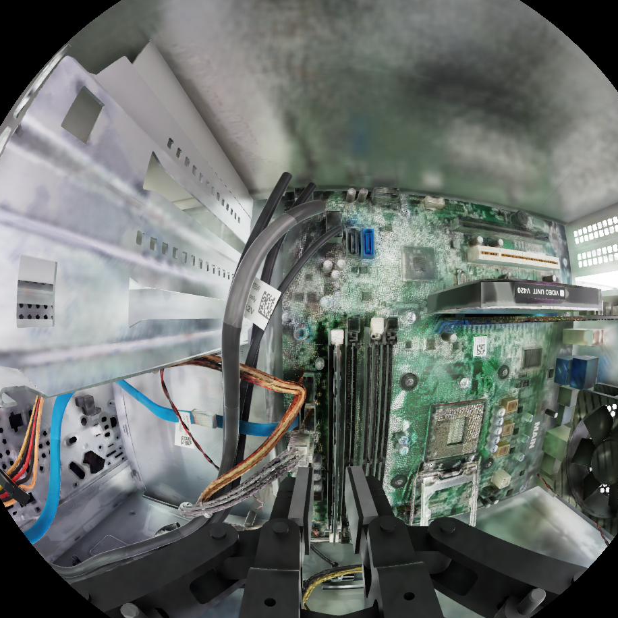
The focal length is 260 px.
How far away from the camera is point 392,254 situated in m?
0.146

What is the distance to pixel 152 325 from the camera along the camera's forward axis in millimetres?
60

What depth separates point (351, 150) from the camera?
10.9cm

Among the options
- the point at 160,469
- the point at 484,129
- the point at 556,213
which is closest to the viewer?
the point at 484,129

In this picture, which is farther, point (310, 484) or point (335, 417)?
point (335, 417)

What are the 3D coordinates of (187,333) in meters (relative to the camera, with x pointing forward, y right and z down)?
(0.081, -0.042, 0.008)

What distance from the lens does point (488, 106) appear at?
0.195ft

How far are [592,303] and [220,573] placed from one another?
190mm

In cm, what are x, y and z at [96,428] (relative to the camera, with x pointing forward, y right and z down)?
(13.7, -17.0, 9.3)

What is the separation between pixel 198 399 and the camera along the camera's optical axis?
0.532ft

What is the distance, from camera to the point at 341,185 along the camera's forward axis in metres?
0.146

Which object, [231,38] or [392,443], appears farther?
[392,443]

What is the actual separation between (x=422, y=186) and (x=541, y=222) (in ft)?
0.387

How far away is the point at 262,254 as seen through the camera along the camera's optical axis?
0.082 m

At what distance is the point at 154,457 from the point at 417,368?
0.717 ft

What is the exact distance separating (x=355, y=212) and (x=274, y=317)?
0.268ft

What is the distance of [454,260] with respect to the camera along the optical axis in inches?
5.64
